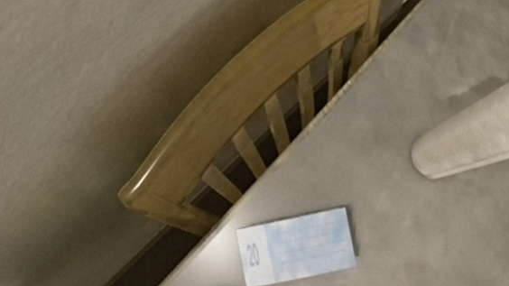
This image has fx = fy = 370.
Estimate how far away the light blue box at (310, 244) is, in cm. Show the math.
Real span ~ 12.6 cm
Edges: (241, 258), (350, 236)
Span in pixels = sqrt((350 - 241)**2 + (258 - 236)**2) = 111 px
Distance from the camera = focal length * real span / span in pixels = 370 * 12.6 / 111 = 42.0 cm
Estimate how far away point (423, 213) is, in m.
0.48
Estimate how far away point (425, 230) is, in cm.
47.3
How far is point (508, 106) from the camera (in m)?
0.25
